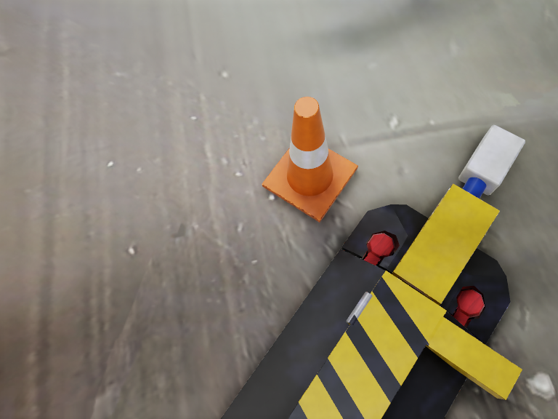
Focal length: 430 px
Estimate depth: the cone at [309, 182]. Answer: Roughly 9.4in.
The spot at [502, 174] is how far from the camera? Answer: It's about 9.2in away.
What is the true 3D distance from the cone at [309, 182] to the spot at [250, 116]? Answer: Roughly 2.9in in a straight line.
Can you tell me which is farther away, the spot at [36, 375] or the spot at [264, 78]? Answer: The more distant is the spot at [264, 78].
which is deeper the spot at [441, 400] or the spot at [35, 288] Answer: That's the spot at [35, 288].
